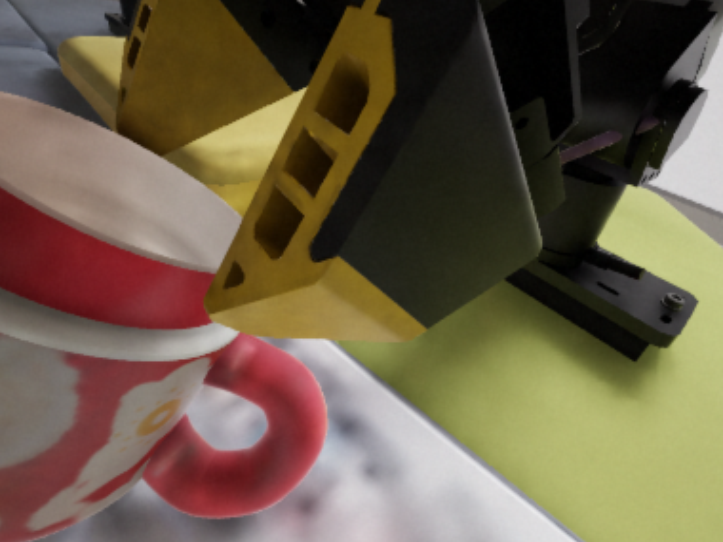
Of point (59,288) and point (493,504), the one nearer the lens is point (59,288).
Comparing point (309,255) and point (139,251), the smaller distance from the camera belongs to point (309,255).
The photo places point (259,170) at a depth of 31 cm.
